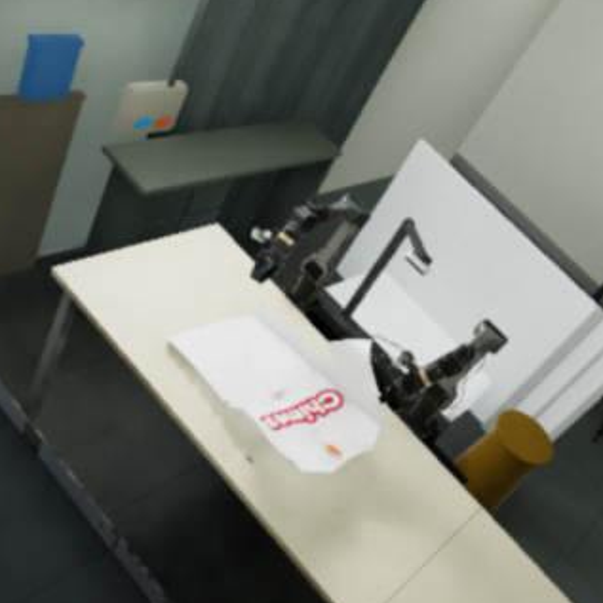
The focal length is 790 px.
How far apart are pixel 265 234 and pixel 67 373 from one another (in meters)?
1.199

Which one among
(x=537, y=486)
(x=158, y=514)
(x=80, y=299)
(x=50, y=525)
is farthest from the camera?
(x=537, y=486)

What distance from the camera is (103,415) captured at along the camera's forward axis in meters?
3.050

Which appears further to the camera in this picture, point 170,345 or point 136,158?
point 136,158

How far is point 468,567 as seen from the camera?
2.290 metres

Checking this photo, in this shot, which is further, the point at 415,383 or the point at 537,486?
the point at 537,486

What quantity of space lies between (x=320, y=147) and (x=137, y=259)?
1384mm

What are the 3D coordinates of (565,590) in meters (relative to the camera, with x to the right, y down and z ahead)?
(1.201, 1.314, 3.443)

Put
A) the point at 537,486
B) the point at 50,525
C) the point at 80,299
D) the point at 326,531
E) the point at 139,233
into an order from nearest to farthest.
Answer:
the point at 326,531 → the point at 80,299 → the point at 50,525 → the point at 139,233 → the point at 537,486

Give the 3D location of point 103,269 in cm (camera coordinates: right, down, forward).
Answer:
(-61.6, -9.8, 251.1)

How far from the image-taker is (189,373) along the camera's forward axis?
7.736 ft

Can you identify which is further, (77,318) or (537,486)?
(537,486)

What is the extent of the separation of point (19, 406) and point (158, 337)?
2.743 ft

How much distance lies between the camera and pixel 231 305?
8.701 feet

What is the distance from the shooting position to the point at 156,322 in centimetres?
244.9

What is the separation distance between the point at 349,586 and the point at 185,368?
0.796 metres

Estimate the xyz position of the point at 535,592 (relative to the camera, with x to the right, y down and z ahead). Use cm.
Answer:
(71.9, 89.5, 233.4)

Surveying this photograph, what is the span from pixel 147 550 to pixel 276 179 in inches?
79.32

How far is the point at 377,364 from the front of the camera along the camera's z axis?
2764 mm

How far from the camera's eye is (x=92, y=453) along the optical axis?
2.910 meters

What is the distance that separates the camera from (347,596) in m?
2.043

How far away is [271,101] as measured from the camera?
366.2 cm

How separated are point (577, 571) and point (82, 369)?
7.904 feet
